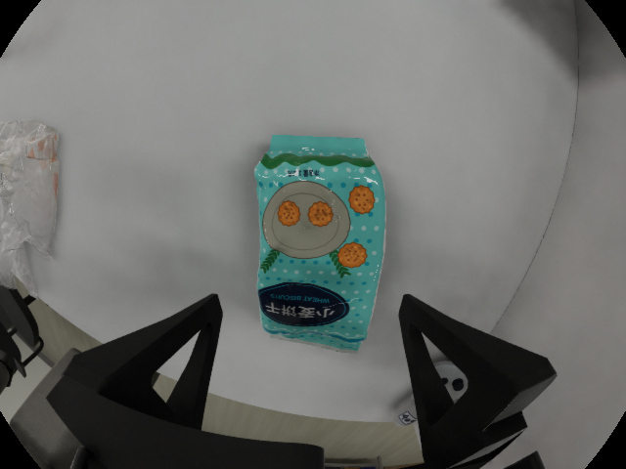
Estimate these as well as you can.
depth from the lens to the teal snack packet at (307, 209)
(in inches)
5.2 in
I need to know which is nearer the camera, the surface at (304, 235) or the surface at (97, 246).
the surface at (304, 235)
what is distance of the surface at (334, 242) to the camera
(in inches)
5.6 in
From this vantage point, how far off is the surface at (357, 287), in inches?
5.9 in
